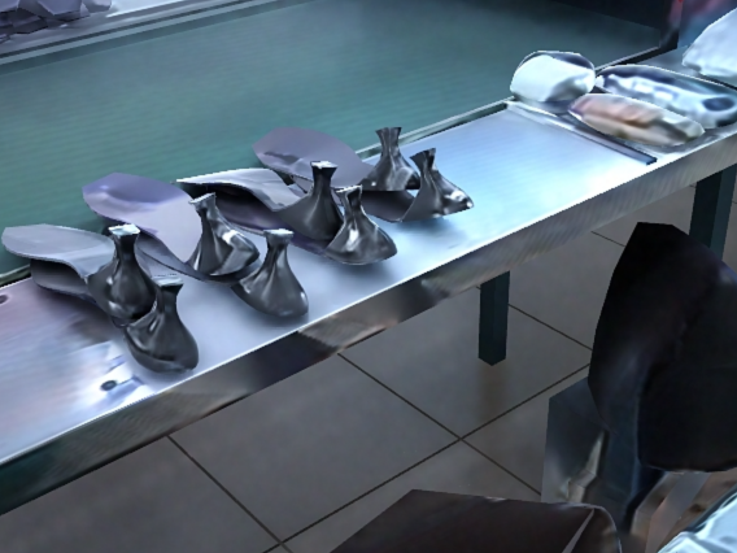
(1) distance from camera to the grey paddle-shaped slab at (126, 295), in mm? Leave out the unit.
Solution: 719
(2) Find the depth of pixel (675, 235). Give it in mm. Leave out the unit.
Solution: 1353
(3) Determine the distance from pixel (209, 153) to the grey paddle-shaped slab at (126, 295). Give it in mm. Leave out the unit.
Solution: 359
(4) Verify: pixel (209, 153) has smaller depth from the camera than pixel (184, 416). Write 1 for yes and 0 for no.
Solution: 0
